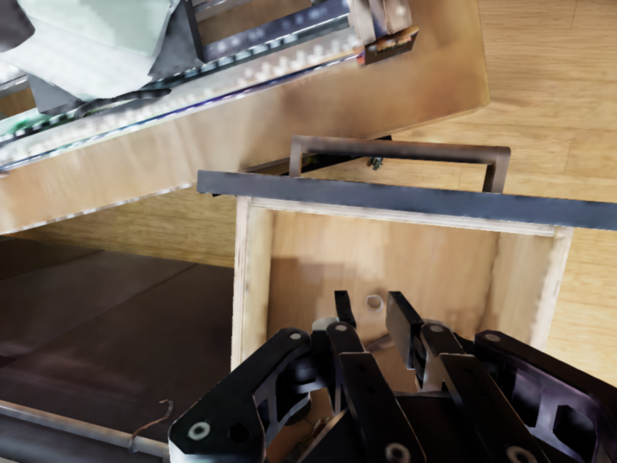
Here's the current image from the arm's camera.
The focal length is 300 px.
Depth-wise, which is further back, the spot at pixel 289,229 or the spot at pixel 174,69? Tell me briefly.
The spot at pixel 289,229, by depth.

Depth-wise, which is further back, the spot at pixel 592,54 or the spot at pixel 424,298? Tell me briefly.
The spot at pixel 592,54, by depth.

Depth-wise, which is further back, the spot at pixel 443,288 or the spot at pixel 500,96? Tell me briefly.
The spot at pixel 500,96, by depth.

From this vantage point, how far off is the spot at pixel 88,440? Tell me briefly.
About 37.4 cm.

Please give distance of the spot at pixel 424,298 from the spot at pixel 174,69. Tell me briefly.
I get 33.8 cm.

